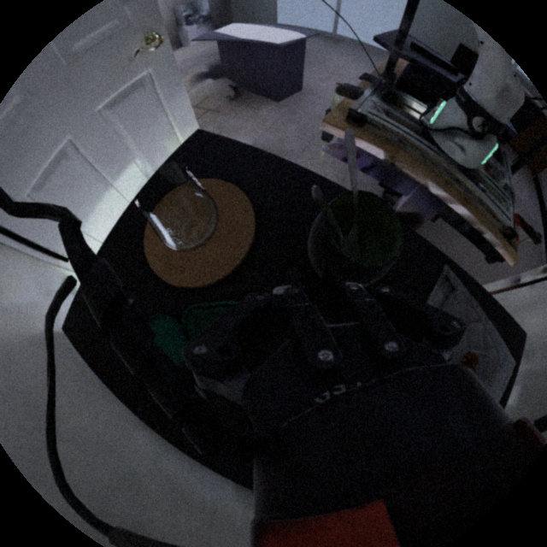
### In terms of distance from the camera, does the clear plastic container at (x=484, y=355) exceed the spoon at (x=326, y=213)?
yes

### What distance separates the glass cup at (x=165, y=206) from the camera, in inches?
11.1 in

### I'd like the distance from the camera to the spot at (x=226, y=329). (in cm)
9.2 cm

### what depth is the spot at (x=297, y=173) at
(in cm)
34.4 cm

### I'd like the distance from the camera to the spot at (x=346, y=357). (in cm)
7.6 cm

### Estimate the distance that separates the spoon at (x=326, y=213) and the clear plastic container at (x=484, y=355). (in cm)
36.0 cm

